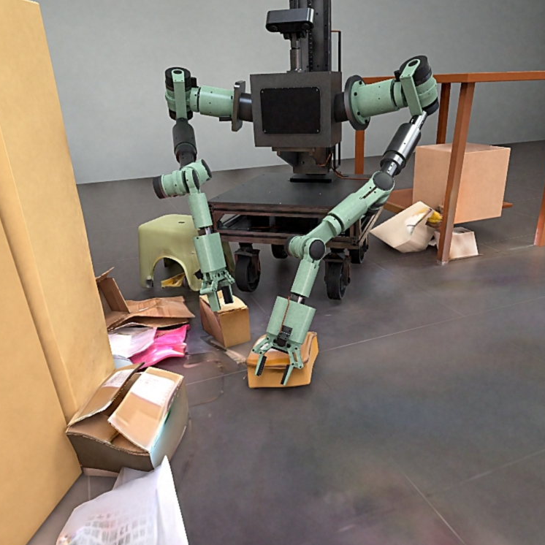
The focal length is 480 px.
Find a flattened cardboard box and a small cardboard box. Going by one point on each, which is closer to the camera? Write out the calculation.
Flattened cardboard box: at (166, 314), depth: about 155.8 cm
Small cardboard box: at (123, 404), depth: about 96.7 cm
Depths: 96.7 < 155.8
Closer: small cardboard box
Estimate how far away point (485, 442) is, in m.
1.054
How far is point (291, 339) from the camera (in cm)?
115.5
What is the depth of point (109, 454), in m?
0.933
